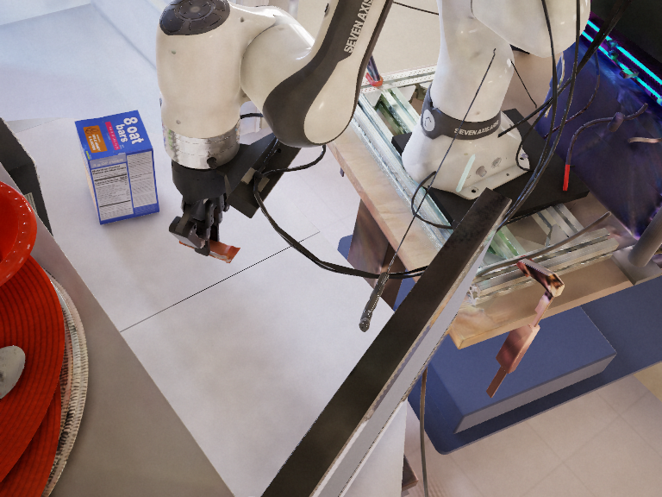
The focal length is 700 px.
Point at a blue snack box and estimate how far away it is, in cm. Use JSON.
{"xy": [110, 169], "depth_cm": 101.2}
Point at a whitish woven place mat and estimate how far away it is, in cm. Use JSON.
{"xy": [59, 468], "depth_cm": 53.9}
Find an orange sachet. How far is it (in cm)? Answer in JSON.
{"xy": [217, 248], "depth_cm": 95.7}
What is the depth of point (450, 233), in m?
1.107
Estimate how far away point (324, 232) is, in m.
2.101
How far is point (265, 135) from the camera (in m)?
2.341
